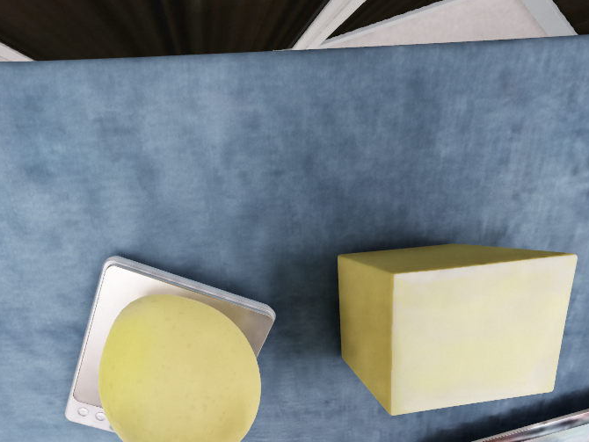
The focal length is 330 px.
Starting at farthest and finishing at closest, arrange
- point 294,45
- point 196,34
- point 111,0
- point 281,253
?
point 294,45 → point 196,34 → point 111,0 → point 281,253

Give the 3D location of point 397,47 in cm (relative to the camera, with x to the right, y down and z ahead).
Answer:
(4.2, -7.9, 19.8)

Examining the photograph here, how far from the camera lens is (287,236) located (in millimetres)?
200

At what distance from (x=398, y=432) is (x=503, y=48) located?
240 mm

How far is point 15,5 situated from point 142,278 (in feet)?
1.413

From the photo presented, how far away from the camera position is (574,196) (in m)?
0.240

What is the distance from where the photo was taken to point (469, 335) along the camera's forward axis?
159mm

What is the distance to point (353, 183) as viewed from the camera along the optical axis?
8.04 inches

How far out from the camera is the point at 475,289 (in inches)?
6.08

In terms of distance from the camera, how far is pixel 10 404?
0.168 m

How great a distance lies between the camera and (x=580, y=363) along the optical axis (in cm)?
27.1

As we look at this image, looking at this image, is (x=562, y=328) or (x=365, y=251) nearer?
(x=562, y=328)

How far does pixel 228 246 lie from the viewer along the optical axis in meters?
0.191

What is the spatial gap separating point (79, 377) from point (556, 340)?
239 mm

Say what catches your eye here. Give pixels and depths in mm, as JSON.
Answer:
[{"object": "yellow block", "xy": [417, 325], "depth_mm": 152}, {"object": "yellow pear", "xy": [173, 405], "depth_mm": 106}]

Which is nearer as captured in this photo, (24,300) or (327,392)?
(24,300)

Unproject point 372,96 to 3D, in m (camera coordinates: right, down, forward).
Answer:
(0.032, -0.058, 0.198)

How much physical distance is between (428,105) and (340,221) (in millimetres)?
69
